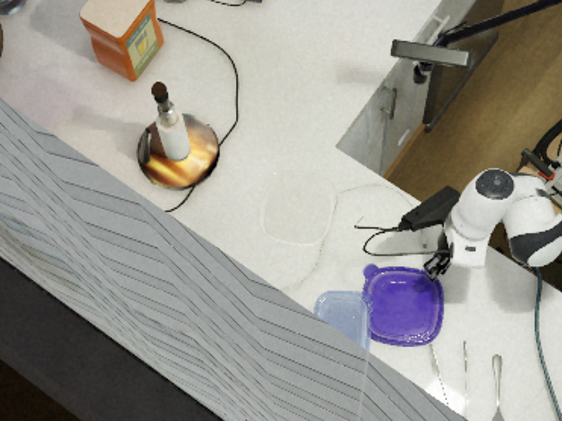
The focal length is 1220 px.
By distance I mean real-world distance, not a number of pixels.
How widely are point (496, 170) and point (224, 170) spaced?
67.3 cm

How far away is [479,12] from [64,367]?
5.034 feet

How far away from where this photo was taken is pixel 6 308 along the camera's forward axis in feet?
8.647

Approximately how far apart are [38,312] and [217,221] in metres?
0.437

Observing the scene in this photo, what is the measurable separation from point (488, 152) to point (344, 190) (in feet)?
3.687

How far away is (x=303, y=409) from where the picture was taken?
176.4 cm

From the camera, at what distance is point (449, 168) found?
3.695 metres

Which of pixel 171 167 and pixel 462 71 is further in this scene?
pixel 462 71

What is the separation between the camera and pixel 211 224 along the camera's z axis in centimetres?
268.6

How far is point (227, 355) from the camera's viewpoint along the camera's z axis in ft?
5.880

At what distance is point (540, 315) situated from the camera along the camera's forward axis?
2590 millimetres

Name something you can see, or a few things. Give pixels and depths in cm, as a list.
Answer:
- orange container [137, 43]: 269.6 cm

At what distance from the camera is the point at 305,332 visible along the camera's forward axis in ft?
4.347

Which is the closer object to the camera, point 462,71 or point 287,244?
point 287,244

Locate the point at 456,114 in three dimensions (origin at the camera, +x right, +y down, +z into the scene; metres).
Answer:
(0.534, -0.293, 3.757)

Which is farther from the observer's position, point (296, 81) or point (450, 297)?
point (296, 81)

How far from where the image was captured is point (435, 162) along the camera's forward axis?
370.4 cm

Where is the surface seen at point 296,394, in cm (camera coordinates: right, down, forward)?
(2.1, 25.6, 169.7)
